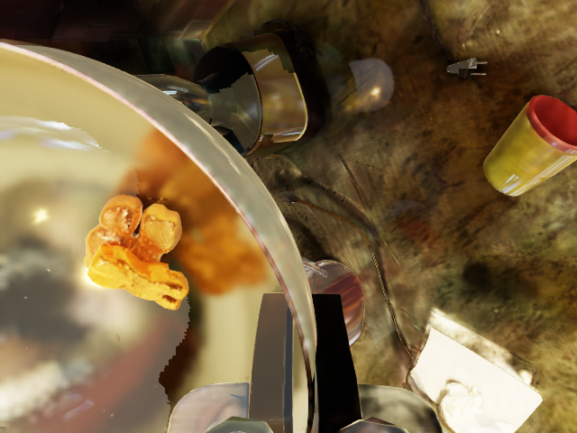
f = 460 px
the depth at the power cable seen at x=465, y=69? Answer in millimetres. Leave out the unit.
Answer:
550
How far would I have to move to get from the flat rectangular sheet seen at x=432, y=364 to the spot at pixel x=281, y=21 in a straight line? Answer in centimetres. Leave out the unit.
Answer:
59
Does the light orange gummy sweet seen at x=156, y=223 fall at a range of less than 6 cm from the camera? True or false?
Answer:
False.
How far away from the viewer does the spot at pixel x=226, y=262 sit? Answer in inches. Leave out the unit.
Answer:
5
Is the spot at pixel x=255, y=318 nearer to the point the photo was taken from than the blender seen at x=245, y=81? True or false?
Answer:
True.
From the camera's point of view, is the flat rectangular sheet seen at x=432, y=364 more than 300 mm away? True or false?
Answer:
True.
